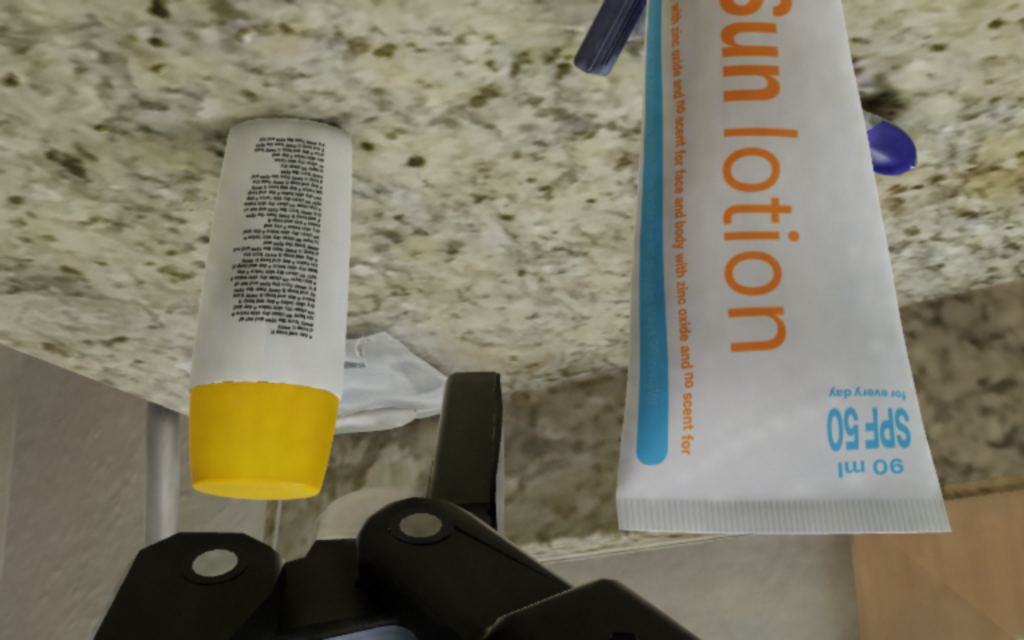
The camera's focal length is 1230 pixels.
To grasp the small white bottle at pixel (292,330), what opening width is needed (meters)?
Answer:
around 0.041 m
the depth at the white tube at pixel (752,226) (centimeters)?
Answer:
around 20.9 cm
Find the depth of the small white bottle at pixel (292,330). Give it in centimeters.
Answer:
around 34.5 cm
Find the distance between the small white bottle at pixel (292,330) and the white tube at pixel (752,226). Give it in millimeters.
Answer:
around 171 mm
